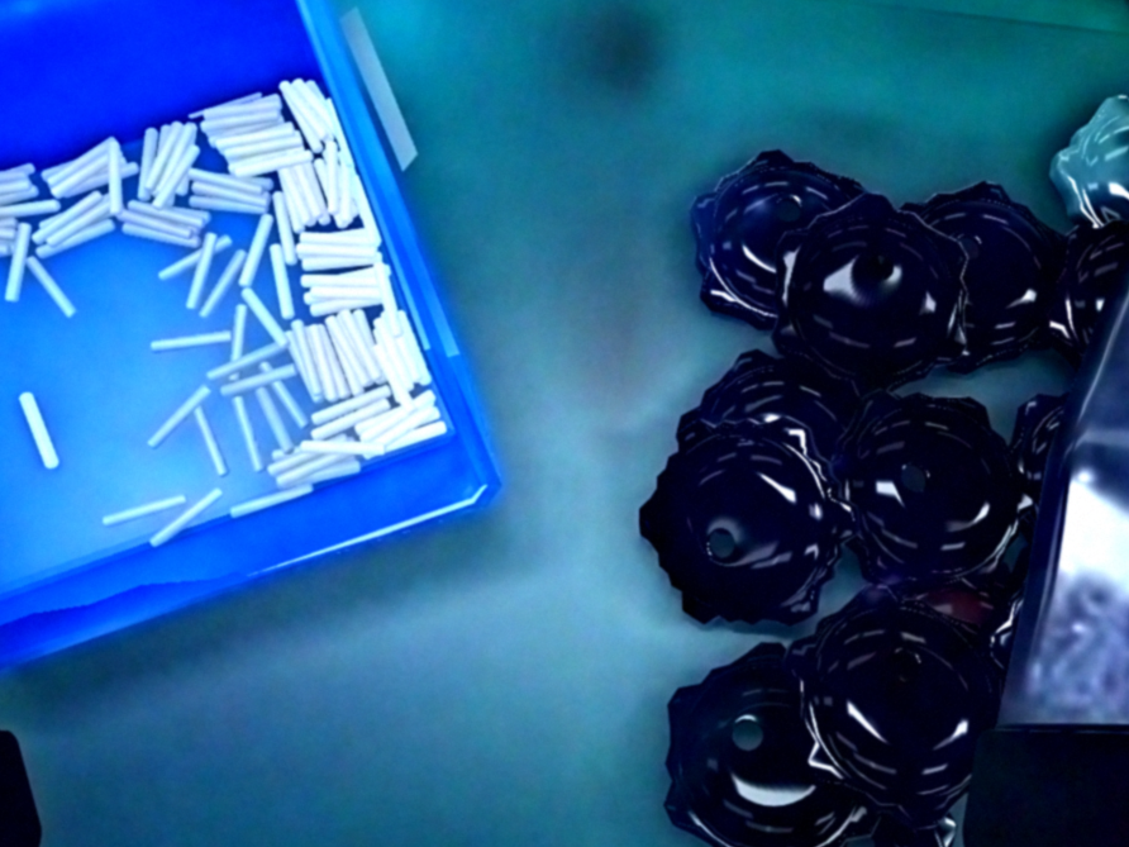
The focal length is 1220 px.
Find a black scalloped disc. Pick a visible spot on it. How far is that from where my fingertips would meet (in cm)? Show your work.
Where the fingertips would meet: at (499, 778), depth ≈ 9.6 cm
Black scalloped disc: at (853, 329), depth ≈ 27.4 cm
Forward = object depth - fingertip depth = 27.4 - 9.6 = 17.8 cm
Right of the fingertips ≈ 6.3 cm
Down from the fingertips ≈ -3.9 cm
Total distance = √(forward² + right² + down²) = √(17.8² + 6.3² + (-3.9)²) = 19.3 cm
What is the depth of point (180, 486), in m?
0.280
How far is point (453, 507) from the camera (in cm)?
24.2
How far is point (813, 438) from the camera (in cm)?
26.7
